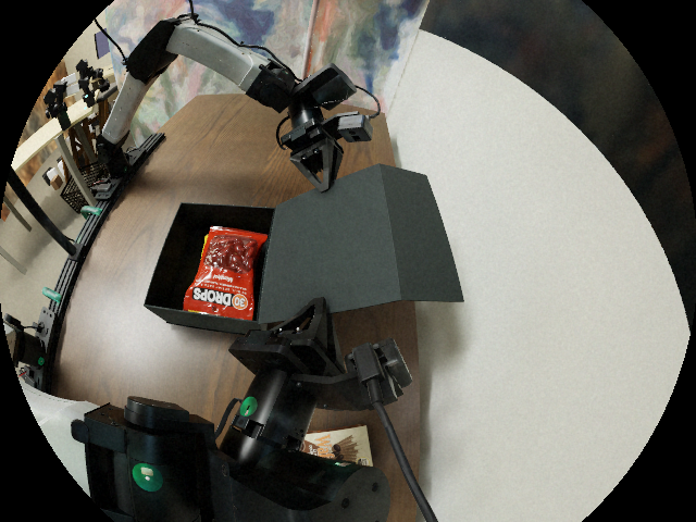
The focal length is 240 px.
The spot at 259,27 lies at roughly 0.647 m from the camera.
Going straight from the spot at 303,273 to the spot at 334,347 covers 0.108 m.
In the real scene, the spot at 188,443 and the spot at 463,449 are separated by 0.398 m, point to point.
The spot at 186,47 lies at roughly 0.207 m from the camera.
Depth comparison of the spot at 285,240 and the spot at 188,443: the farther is the spot at 285,240.
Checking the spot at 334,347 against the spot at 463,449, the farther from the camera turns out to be the spot at 463,449.
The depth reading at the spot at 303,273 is 0.287 m.
